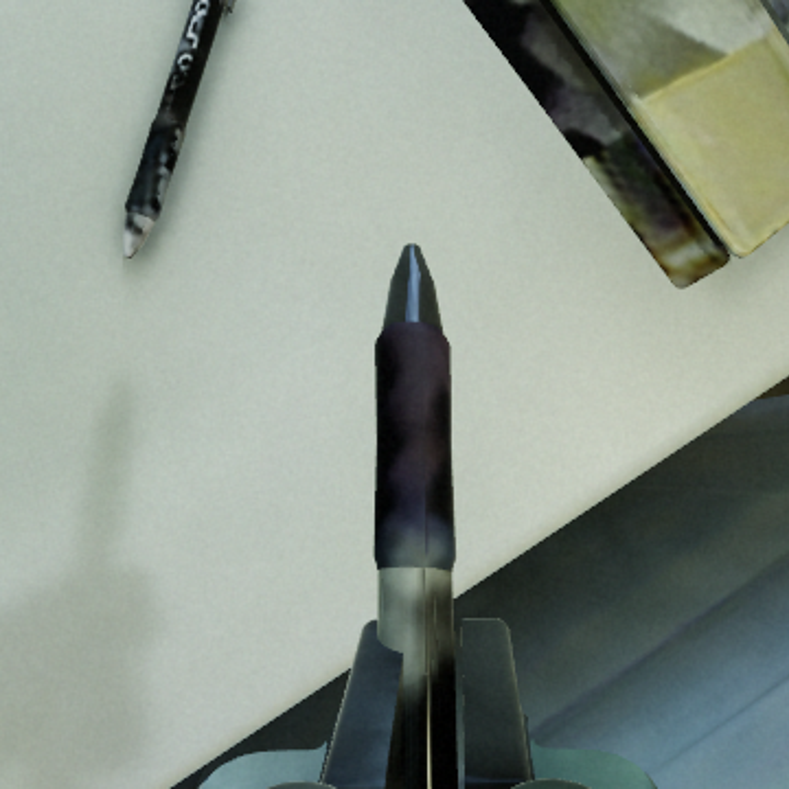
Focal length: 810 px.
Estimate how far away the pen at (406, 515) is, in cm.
10.3
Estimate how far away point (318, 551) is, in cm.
27.4
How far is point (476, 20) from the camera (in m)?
0.296
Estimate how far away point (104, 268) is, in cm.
27.3
